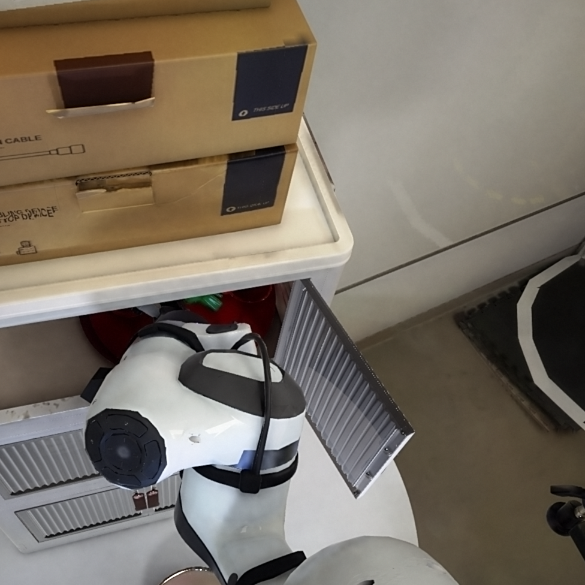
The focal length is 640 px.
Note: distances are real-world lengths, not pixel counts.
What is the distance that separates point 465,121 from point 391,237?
0.388 m

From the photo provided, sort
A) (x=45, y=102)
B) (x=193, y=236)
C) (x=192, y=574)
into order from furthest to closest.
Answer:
(x=192, y=574), (x=193, y=236), (x=45, y=102)

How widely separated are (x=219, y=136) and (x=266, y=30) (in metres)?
0.092

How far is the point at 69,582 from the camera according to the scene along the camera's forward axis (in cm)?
116.5

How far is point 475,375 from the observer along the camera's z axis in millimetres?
2385

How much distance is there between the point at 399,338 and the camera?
242.8cm

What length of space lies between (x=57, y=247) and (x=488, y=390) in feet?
6.748

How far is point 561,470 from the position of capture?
2222mm

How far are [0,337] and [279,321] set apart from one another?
1.205 feet

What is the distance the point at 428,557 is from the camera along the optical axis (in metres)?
0.367

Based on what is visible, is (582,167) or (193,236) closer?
(193,236)

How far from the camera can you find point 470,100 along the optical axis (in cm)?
136.4

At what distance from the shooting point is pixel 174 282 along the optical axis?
0.583 metres

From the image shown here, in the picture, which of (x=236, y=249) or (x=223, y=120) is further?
(x=236, y=249)

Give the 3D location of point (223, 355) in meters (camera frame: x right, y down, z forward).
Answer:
(-0.060, 0.055, 0.557)

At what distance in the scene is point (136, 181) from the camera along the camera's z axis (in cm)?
52.5

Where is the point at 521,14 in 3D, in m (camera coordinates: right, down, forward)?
(0.436, -0.530, 1.214)
